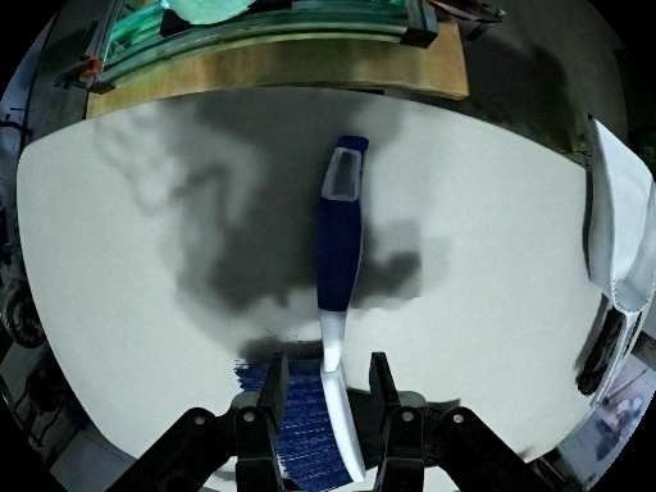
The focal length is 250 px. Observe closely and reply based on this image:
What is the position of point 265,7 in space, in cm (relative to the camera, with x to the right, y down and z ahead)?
(-7.0, -27.0, 17.9)

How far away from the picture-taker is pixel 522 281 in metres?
0.162

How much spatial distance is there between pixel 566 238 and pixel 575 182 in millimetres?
54

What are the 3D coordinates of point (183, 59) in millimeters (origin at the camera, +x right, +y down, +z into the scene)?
(-197, -255, 228)

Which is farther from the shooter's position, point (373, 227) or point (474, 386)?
point (474, 386)

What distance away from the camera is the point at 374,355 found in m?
0.111

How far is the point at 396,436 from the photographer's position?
6.3 cm

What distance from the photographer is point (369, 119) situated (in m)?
0.136

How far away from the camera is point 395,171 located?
0.144m

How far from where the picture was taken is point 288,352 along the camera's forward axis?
0.176m

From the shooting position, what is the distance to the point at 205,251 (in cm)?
15.6

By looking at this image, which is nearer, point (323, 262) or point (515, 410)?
point (323, 262)

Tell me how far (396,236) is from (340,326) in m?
0.066

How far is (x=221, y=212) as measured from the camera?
15.0 cm

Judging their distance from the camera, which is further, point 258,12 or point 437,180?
point 258,12

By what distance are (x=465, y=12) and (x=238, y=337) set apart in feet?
1.409

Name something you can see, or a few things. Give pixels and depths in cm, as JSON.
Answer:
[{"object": "white dustpan", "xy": [607, 242], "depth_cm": 11.7}]

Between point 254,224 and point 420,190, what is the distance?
108mm
